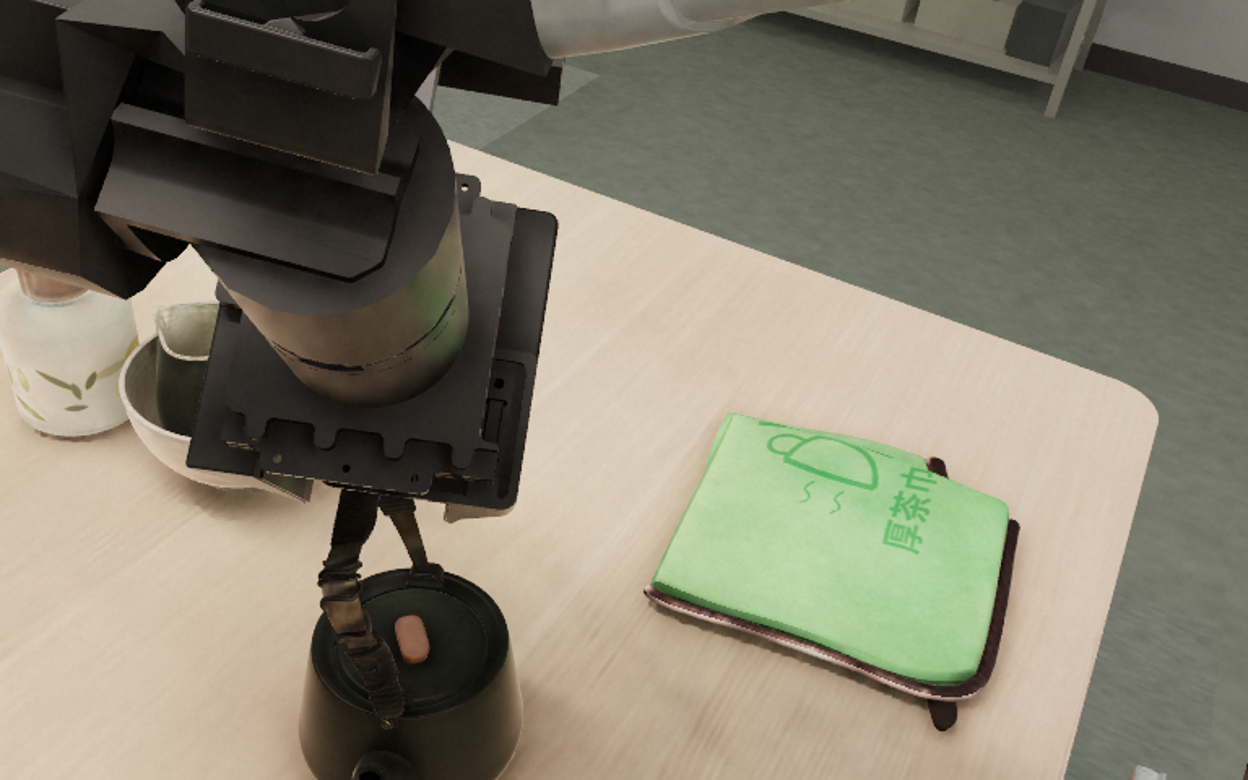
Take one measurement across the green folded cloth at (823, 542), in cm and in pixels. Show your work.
Real size ≈ 17.3 cm
Opposite edges: (697, 485), (1003, 623)
Size in the image = √((1003 − 697)² + (623 − 485)²) = 336 px
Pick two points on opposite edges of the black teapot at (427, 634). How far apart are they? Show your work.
Real size ≈ 7.9 cm
Opposite edges: (312, 634), (509, 634)
Size in the image = 509 − 312 = 197 px
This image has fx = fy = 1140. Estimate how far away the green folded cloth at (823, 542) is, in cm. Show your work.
Distance from the camera = focal length × real size ÷ size in the image = 1140 × 17.3 ÷ 336 = 58.7 cm
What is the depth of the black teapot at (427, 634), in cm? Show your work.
Distance from the camera = focal length × real size ÷ size in the image = 1140 × 7.9 ÷ 197 = 45.7 cm
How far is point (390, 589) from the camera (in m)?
0.48
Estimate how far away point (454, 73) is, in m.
0.34
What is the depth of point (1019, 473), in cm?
68.7
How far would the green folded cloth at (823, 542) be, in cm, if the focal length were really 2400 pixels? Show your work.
Distance from the camera = focal length × real size ÷ size in the image = 2400 × 17.3 ÷ 336 = 123.6 cm
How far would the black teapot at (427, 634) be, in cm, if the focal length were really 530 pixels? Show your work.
Distance from the camera = focal length × real size ÷ size in the image = 530 × 7.9 ÷ 197 = 21.3 cm
